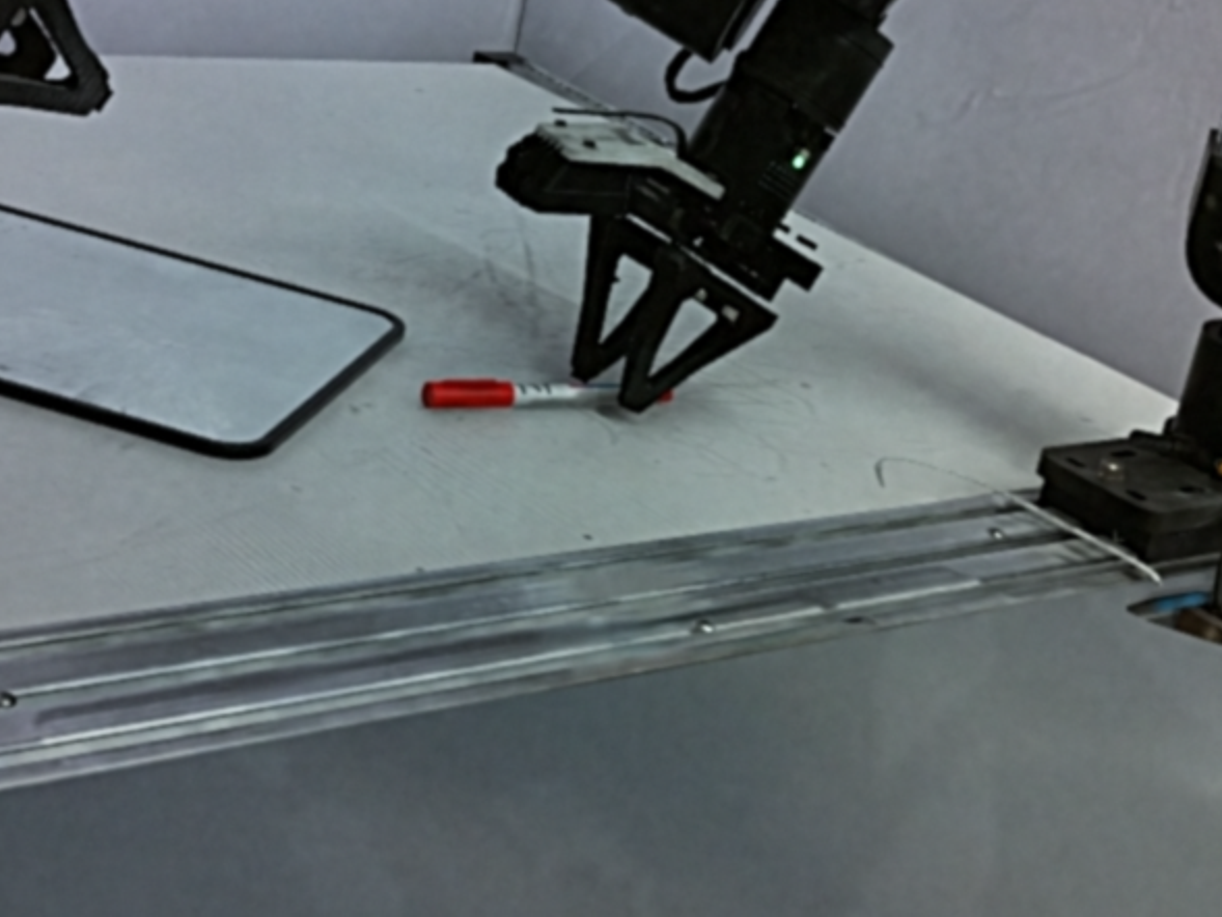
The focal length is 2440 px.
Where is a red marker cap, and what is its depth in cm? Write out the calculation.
Position in the image: (463, 395)
Opposite edges: (421, 394), (514, 394)
Size in pixels = 514 - 421 = 93 px
Real size: about 4.3 cm
Depth = focal length * real size / size in pixels = 2440 * 4.3 / 93 = 112.8 cm
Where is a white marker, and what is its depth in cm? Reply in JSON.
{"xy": [600, 393], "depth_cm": 112.1}
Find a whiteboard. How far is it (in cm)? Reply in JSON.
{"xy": [274, 343], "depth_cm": 110.2}
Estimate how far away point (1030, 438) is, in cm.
121.2
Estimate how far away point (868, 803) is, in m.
0.79
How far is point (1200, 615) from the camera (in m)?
1.04
